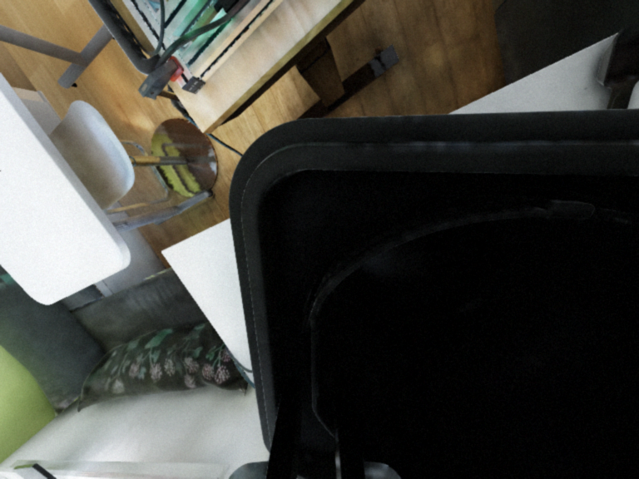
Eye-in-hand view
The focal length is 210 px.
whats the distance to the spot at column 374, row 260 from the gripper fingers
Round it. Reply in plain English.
The gap between the jaw tips and the spot at column 374, row 260 is about 11 cm.

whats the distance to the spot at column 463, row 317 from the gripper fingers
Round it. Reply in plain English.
The gap between the jaw tips and the spot at column 463, row 317 is about 14 cm.

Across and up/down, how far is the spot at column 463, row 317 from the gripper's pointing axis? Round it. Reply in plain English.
The alignment correction needed for the spot at column 463, row 317 in the tool frame is 11 cm right and 2 cm down.

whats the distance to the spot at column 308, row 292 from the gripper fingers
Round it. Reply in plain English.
The gap between the jaw tips and the spot at column 308, row 292 is about 5 cm.

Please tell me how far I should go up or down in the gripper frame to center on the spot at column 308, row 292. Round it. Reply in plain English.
The gripper's vertical error to the spot at column 308, row 292, expressed in its own frame, is 4 cm up.

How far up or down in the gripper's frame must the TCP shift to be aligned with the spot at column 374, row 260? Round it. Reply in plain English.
The up/down move of the end effector in its own frame that lines it up with the spot at column 374, row 260 is 2 cm up.

